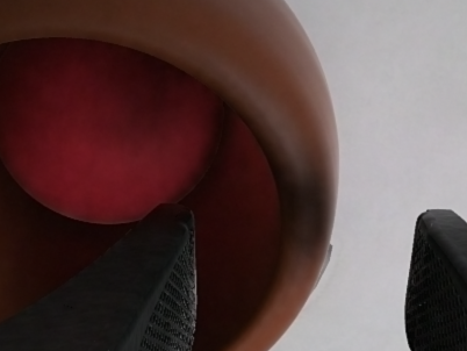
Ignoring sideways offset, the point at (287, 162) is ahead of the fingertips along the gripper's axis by 6 mm.
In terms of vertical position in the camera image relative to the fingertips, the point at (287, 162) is further up.
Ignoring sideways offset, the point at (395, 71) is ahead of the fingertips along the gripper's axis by 119 mm.
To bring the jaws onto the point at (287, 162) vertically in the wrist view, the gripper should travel 15 mm up.
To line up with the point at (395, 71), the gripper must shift right.
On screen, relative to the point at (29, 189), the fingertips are lower.
